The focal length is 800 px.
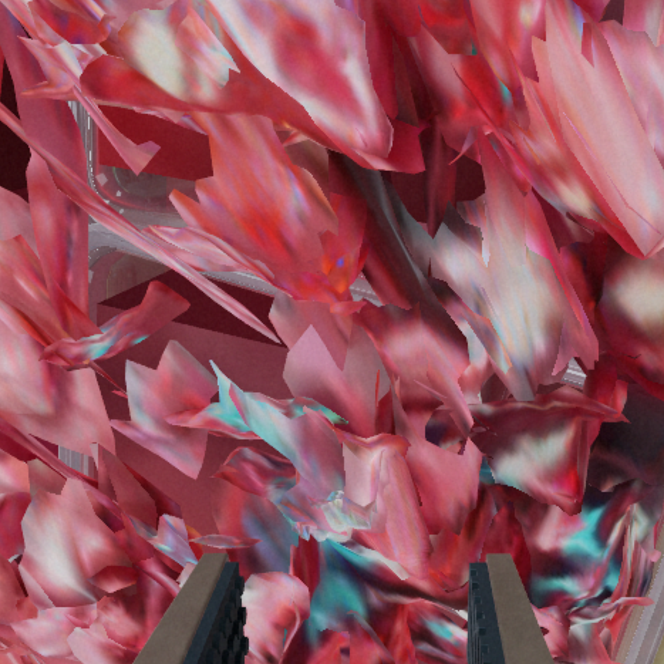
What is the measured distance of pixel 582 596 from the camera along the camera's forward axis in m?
0.194

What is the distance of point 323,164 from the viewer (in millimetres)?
156

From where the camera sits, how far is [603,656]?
0.655 ft

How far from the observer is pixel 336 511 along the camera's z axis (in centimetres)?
16.6

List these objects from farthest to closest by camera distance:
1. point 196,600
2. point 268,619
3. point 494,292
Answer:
point 268,619, point 494,292, point 196,600

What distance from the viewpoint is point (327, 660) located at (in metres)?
0.193

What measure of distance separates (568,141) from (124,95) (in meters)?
0.080

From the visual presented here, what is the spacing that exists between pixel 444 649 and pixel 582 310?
10.2cm

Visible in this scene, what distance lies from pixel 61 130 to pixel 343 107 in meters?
0.078

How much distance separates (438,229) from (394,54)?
0.110 feet

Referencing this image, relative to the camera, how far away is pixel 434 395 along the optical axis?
167 millimetres

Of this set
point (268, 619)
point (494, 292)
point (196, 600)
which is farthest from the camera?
point (268, 619)

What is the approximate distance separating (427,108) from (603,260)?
0.159 ft

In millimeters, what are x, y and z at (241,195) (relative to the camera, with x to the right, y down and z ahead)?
(-17, -26, 159)

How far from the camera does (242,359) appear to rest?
22.7cm

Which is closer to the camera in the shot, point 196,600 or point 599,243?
point 196,600

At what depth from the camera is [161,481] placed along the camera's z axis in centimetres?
24.6

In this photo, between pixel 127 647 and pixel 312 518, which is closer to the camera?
pixel 312 518

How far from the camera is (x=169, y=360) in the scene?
0.582 ft

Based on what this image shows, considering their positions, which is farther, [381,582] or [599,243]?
[381,582]

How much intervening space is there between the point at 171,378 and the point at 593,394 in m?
0.092

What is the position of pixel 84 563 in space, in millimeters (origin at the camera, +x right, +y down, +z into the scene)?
(-57, 54, 188)

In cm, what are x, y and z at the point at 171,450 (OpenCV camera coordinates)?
(-3.6, 2.7, 18.6)
